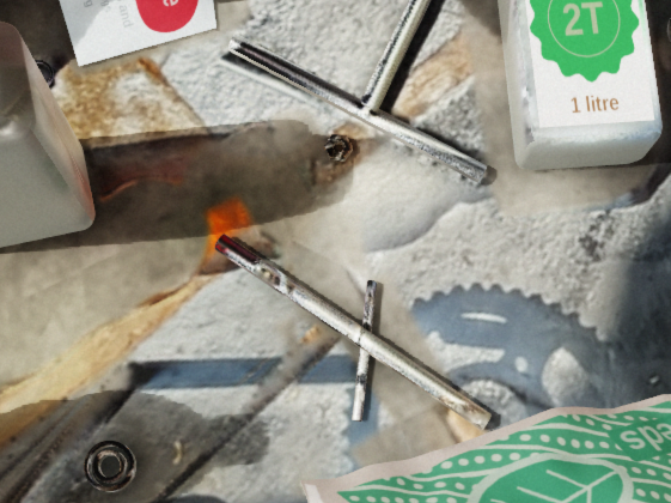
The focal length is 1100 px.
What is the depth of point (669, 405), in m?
0.446
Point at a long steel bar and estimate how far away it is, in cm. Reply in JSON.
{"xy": [346, 328], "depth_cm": 65.1}
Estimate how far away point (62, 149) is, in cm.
58.9
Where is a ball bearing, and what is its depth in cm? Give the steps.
Pixel: (95, 482)
Edges: (84, 466), (136, 466)
Apparent span = 136 - 84 = 52 px
Real span ≈ 3.0 cm
Distance = focal length × real span / apparent span = 1100 × 3.0 / 52 = 63.5 cm
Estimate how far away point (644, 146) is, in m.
0.645
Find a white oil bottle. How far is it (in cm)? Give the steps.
Pixel: (548, 18)
Edges: (502, 40), (648, 24)
Apparent span = √((648 - 502)² + (40 - 24)²) = 147 px
Real span ≈ 8.5 cm
Distance = focal length × real span / apparent span = 1100 × 8.5 / 147 = 63.6 cm
